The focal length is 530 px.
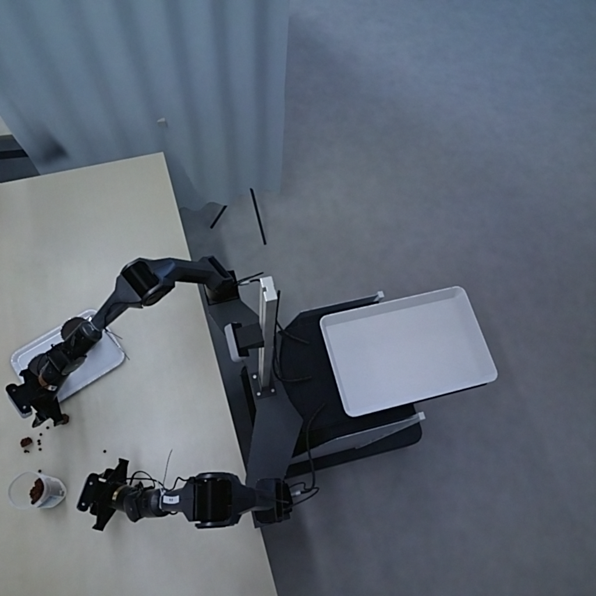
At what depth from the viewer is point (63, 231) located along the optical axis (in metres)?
1.637

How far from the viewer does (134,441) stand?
1.416 metres

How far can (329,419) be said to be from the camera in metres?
1.465

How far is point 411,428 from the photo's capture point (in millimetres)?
2110

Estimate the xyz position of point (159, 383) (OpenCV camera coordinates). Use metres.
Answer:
(-0.390, 0.240, 1.480)

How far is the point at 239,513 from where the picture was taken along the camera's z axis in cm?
98.8

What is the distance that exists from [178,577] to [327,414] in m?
0.556

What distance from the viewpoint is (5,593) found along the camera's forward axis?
4.134 ft

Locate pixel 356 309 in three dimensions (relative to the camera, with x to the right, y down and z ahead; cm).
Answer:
(17.2, 3.5, 154.8)

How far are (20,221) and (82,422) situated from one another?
678mm

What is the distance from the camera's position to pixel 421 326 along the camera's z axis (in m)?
1.584

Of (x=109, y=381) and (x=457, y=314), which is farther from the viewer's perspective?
(x=457, y=314)

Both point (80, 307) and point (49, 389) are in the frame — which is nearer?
point (49, 389)

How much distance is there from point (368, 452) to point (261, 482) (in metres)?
0.946

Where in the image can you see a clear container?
(51, 496)

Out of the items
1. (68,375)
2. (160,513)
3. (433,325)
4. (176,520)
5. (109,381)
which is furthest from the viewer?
(433,325)

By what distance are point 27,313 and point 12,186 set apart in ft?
1.475

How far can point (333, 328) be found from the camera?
1562mm
